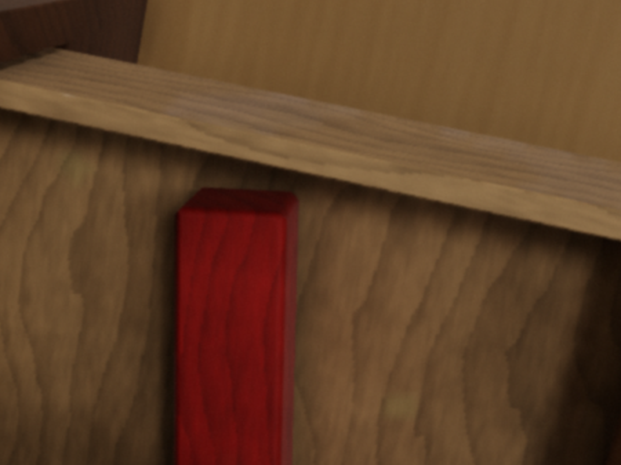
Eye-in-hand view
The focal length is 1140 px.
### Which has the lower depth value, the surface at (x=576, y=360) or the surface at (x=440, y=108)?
surface at (x=576, y=360)

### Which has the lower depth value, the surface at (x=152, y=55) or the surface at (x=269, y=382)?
surface at (x=269, y=382)

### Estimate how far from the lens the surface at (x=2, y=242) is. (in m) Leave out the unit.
0.200

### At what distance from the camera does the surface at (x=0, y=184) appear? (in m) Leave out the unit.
0.197

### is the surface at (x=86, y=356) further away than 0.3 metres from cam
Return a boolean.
False

